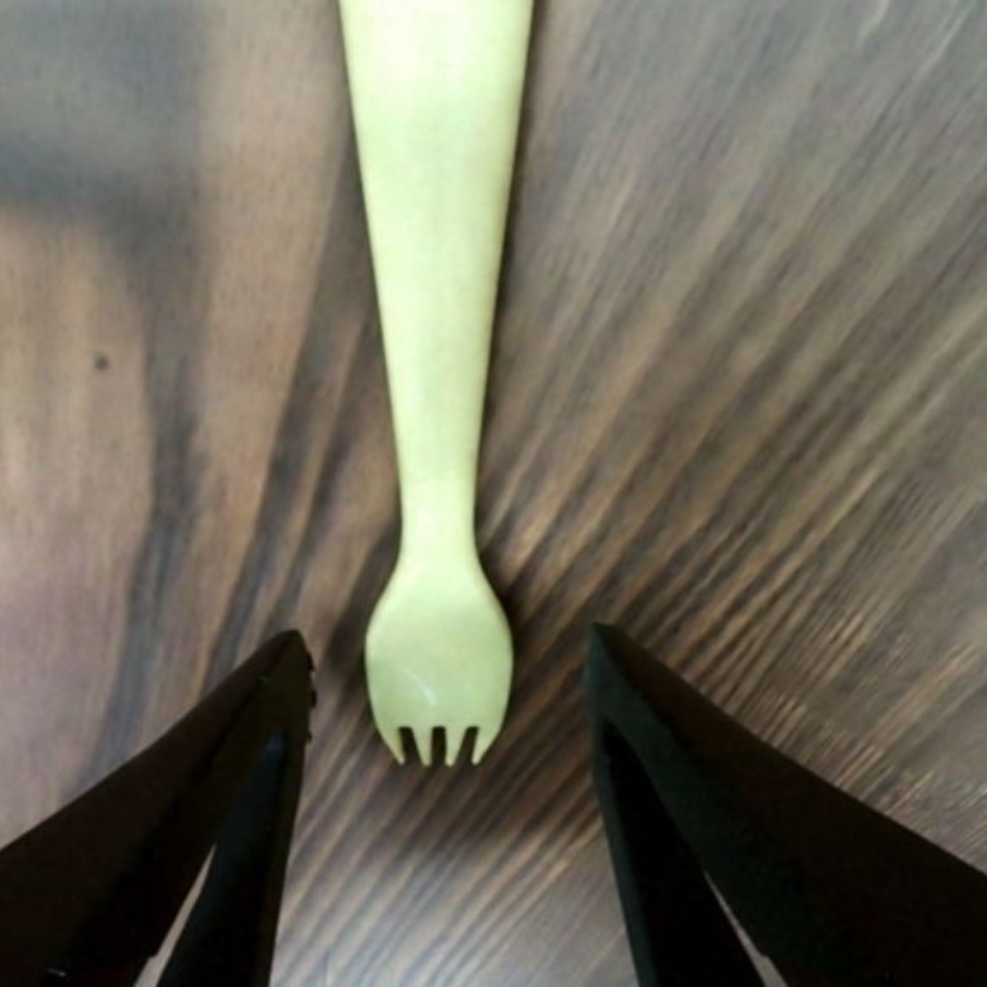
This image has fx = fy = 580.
* **alignment offset from the gripper's centerline to the spot at pixel (299, 821):** 1.3 in left, 2.5 in down
* **claw alignment to the spot at pixel (758, 694):** 2.5 in right, 0.8 in down
* **fingers to the spot at pixel (758, 694) forward along the tool axis:** 0.4 in
* **gripper advance to level with the spot at pixel (299, 821):** 0.4 in
